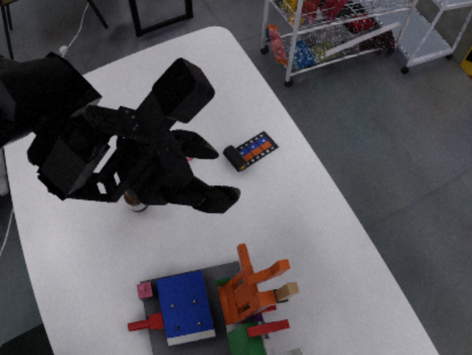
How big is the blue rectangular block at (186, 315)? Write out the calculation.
True size ≈ 10.8 cm
Edge pixels: (179, 275), (192, 342)
Size in pixels = √((192 − 179)² + (342 − 275)²) = 68 px
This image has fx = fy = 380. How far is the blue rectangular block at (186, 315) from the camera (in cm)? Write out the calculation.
Distance from the camera = focal length × true size ÷ size in pixels = 380 × 10.8 ÷ 68 = 60.4 cm
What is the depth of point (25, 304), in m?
1.294
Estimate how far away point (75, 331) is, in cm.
57.3
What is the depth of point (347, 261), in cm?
66.2
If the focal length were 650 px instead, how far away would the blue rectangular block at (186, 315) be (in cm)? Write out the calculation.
Distance from the camera = focal length × true size ÷ size in pixels = 650 × 10.8 ÷ 68 = 103.2 cm
